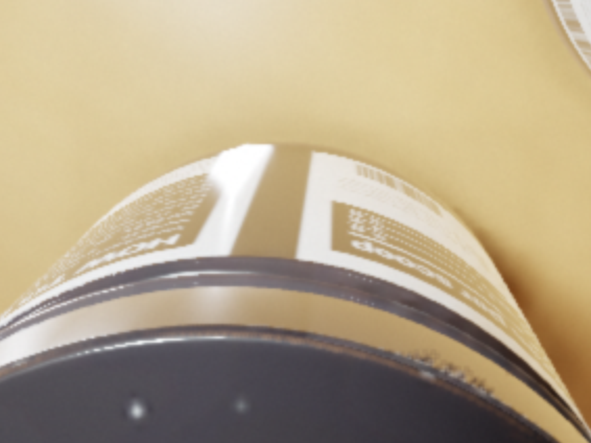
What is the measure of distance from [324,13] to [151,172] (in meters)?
0.061

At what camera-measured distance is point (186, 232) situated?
0.186 meters

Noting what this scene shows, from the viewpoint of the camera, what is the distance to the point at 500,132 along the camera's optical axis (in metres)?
0.305

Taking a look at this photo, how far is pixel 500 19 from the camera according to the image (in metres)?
0.299

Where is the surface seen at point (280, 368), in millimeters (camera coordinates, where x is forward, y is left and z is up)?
(131, 2, -16)

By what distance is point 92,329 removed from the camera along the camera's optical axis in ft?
0.448

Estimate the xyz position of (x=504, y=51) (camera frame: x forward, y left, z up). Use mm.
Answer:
(301, -54, 44)

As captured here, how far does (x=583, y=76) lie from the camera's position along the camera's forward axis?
0.989ft

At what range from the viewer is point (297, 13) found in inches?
11.85

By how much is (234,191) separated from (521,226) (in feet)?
0.371

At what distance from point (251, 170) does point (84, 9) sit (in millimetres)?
84

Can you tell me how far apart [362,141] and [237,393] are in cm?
18.1

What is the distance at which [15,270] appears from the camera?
0.316 meters

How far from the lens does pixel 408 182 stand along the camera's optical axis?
281 mm

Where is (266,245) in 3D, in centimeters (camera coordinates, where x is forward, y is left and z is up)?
(17.3, 0.4, -0.3)

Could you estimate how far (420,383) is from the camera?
0.131m
